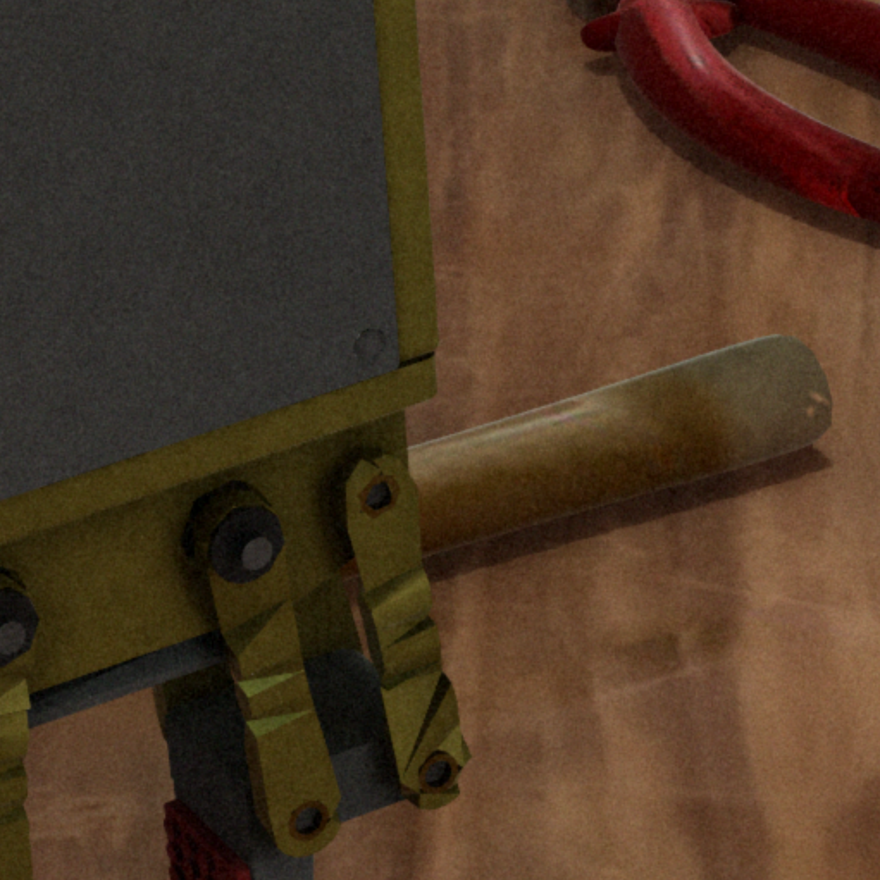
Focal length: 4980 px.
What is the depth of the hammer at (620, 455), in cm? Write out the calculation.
Real size ≈ 2.1 cm
Opposite edges: (601, 387), (633, 497)
Apparent size = √((633 - 601)² + (497 - 387)²) = 115 px
Depth = focal length × real size / apparent size = 4980 × 2.1 / 115 = 90.9 cm
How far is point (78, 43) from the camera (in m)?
0.580
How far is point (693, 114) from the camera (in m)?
1.028
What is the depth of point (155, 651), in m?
0.641
